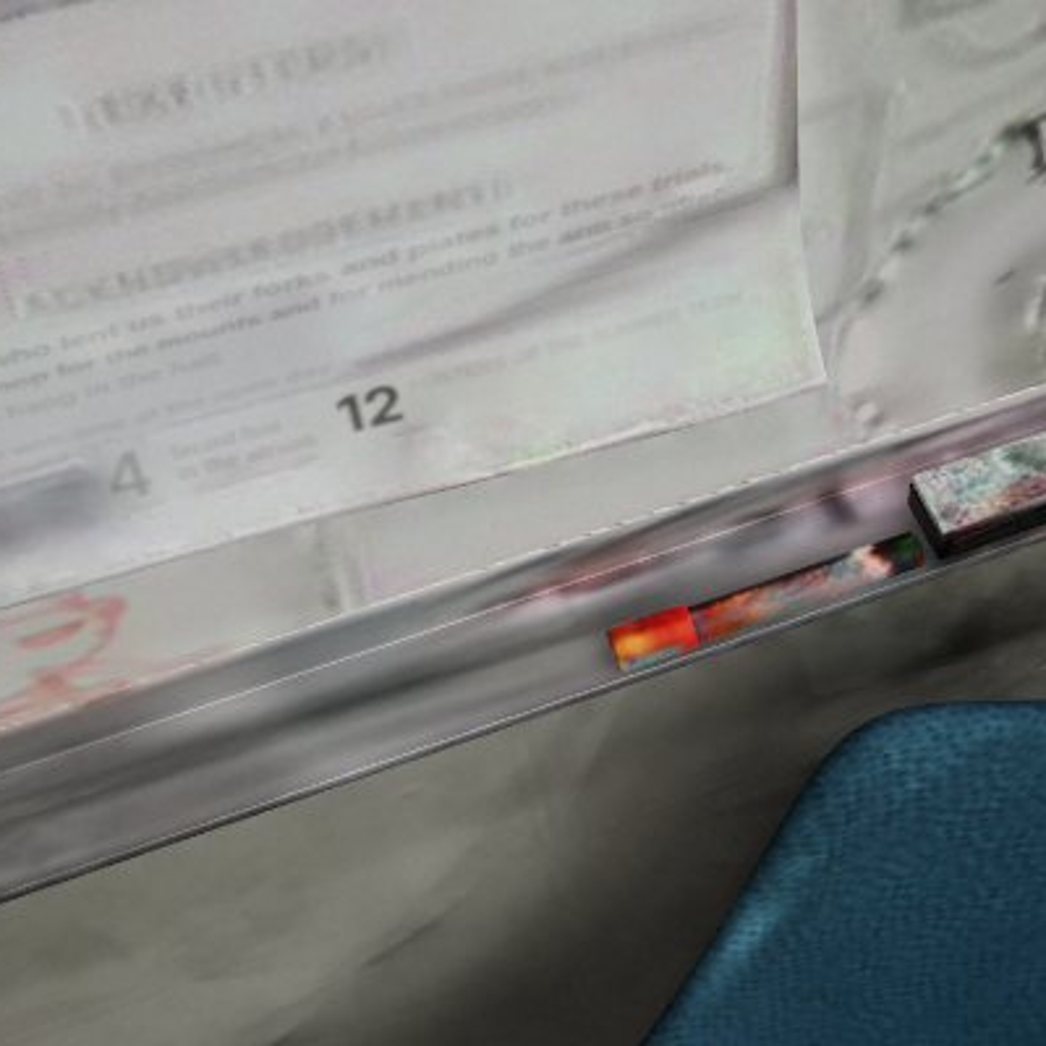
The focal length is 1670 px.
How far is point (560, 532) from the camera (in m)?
0.721
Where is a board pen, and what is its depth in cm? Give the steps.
Pixel: (819, 576)
Edges: (612, 652), (920, 544)
Size in the image = √((920 − 612)² + (652 − 544)²) = 326 px
Actual size ≈ 14.5 cm
Distance = focal length × actual size / size in the image = 1670 × 14.5 / 326 = 74.3 cm
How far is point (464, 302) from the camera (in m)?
0.554
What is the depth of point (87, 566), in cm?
57.7
